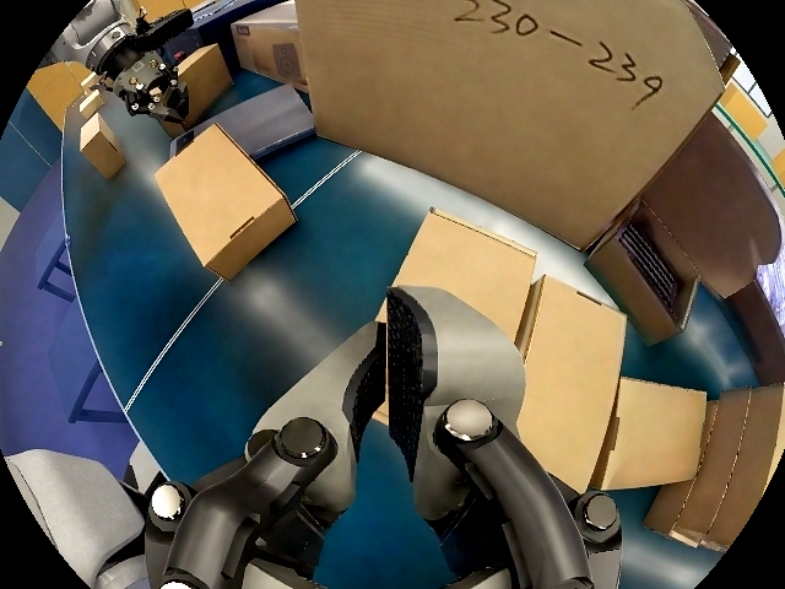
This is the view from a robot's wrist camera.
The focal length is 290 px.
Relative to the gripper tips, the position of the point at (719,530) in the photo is lower.
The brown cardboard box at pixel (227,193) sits 0.27 m from the gripper's fingertips.
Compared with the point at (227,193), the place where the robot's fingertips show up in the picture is lower.
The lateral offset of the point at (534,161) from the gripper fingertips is 0.15 m right.
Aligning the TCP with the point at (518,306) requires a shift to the right.
